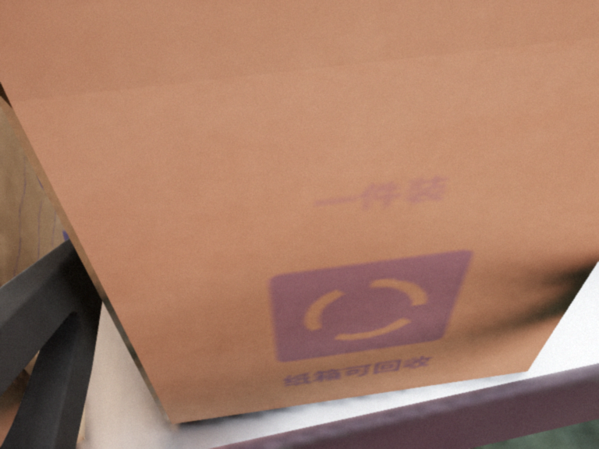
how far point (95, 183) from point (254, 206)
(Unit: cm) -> 2.1 cm
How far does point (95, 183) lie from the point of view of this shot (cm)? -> 7.9 cm
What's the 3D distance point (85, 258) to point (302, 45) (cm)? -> 4.7 cm
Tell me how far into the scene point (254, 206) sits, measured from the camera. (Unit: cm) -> 8.7 cm
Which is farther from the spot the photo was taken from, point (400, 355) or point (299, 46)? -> point (400, 355)
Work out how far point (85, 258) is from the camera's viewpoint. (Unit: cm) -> 9.2 cm
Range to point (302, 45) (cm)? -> 6.7 cm
